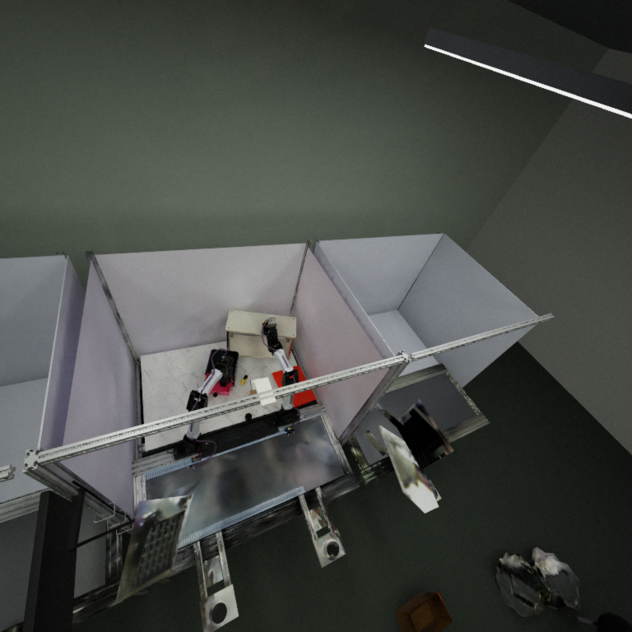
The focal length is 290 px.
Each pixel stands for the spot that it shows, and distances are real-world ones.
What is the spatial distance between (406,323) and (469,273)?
83.6 cm

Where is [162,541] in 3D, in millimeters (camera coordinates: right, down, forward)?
(-633, 931, 1199)

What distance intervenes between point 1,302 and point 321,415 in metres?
1.916

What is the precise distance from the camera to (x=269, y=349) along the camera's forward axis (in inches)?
73.60

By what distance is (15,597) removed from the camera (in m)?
1.257

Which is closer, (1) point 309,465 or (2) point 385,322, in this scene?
(1) point 309,465

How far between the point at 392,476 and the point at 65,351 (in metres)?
2.649

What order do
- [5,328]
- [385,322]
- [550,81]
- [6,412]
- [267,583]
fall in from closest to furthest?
[550,81]
[5,328]
[6,412]
[267,583]
[385,322]

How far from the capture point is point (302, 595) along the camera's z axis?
2.020m

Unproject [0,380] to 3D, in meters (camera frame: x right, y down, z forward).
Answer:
(-1.943, 0.398, 1.792)

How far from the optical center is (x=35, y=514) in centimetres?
144.4

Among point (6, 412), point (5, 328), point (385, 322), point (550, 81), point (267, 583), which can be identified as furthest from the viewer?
point (385, 322)

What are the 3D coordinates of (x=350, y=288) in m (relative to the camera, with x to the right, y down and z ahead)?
(0.304, -0.239, 2.525)

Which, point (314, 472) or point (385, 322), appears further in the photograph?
point (385, 322)

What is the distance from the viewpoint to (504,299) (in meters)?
2.123

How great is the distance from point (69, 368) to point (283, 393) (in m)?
0.903

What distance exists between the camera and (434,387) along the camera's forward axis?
2.516m

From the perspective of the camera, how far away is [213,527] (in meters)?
1.562

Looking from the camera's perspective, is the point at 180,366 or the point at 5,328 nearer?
the point at 5,328

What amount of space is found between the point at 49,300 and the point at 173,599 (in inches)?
78.69

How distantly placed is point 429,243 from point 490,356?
1046 millimetres

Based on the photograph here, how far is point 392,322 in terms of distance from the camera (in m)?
2.961

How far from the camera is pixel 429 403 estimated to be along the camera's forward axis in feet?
7.845
